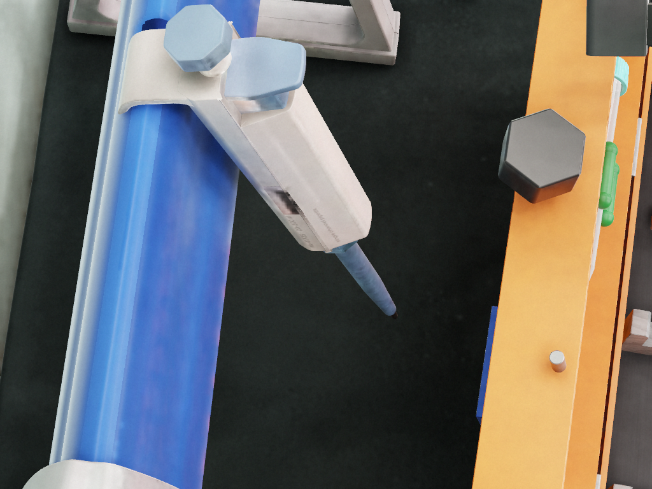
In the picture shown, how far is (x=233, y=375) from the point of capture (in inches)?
25.79

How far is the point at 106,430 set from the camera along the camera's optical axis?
1.231 feet

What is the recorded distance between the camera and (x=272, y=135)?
1.377ft

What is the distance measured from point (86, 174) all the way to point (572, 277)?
11.30 inches

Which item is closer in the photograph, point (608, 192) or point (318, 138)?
point (318, 138)

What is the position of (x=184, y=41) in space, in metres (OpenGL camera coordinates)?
(-0.039, 0.056, -0.385)

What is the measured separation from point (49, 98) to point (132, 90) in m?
0.307

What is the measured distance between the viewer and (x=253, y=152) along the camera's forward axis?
42.7cm

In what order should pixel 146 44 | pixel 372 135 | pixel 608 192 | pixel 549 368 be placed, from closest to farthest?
pixel 146 44 → pixel 549 368 → pixel 608 192 → pixel 372 135

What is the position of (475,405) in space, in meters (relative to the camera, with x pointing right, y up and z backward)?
(0.069, -0.075, -0.652)

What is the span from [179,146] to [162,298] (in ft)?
0.151

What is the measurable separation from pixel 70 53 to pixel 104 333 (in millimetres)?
352

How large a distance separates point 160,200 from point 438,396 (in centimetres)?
28.2

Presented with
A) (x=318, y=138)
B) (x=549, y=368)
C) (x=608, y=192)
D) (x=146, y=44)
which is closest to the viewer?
(x=146, y=44)

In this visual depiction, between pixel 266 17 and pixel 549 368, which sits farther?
pixel 266 17

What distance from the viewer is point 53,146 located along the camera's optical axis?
691mm

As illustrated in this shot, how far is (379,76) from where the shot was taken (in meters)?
0.706

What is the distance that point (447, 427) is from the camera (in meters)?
0.648

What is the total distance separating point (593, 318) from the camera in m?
0.627

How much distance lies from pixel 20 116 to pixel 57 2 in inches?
3.95

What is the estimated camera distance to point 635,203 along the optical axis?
64.6 cm

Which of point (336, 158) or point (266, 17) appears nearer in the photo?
point (336, 158)

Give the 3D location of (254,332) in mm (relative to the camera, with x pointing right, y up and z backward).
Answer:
(-34, -41, -662)
